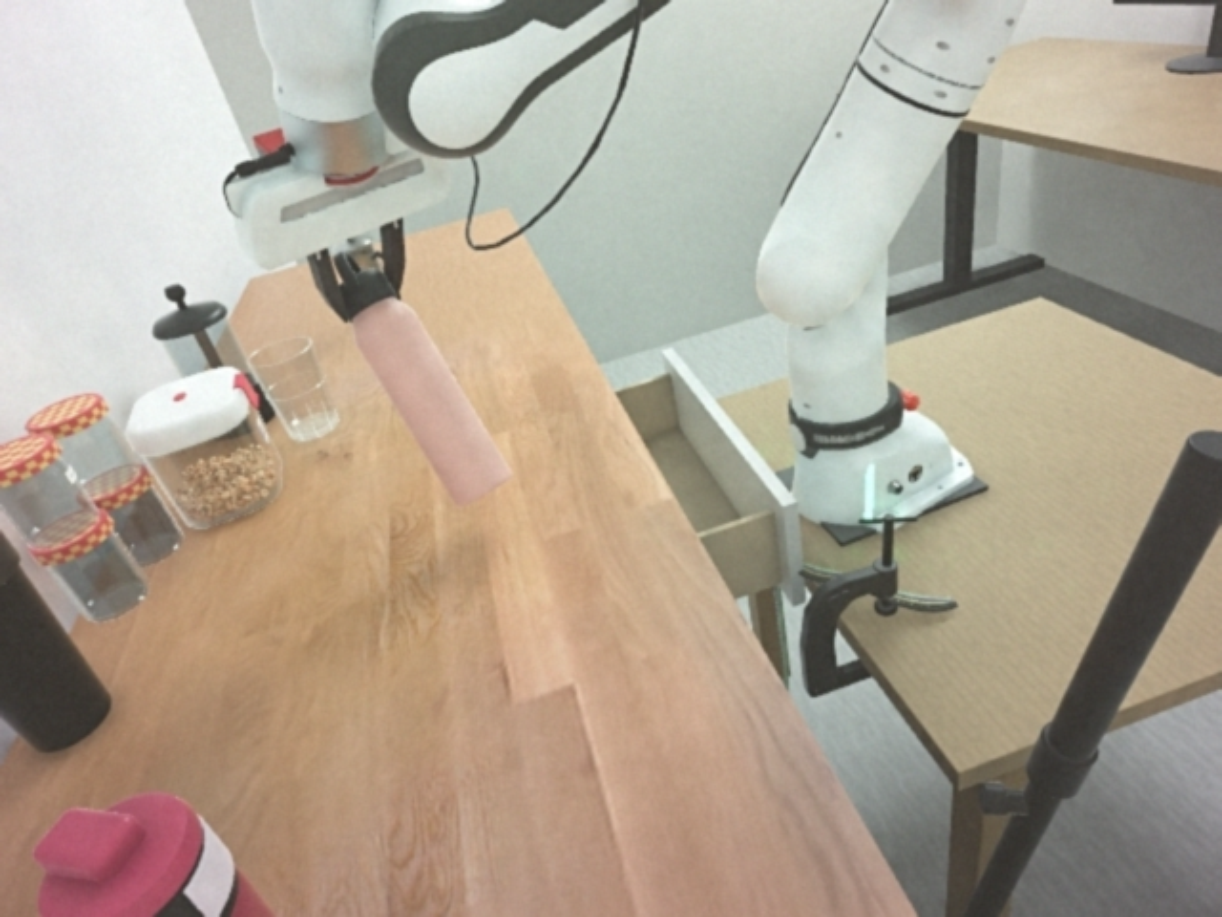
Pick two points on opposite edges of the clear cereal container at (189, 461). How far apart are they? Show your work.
Physical size ~ 19.1 cm
Opposite edges: (178, 380), (230, 519)
Apparent size = sqrt((230 - 178)**2 + (519 - 380)**2) = 148 px
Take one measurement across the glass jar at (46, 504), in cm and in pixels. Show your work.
Physical size ~ 7.5 cm
Opposite edges: (29, 477), (70, 542)
Apparent size = sqrt((70 - 29)**2 + (542 - 477)**2) = 77 px
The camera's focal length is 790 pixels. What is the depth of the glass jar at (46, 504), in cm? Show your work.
Depth = focal length * physical size / apparent size = 790 * 7.5 / 77 = 76.9 cm
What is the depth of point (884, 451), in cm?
92.3
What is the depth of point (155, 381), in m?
1.23
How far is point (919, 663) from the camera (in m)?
0.78
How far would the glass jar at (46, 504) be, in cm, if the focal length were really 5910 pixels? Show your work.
Depth = focal length * physical size / apparent size = 5910 * 7.5 / 77 = 575.6 cm
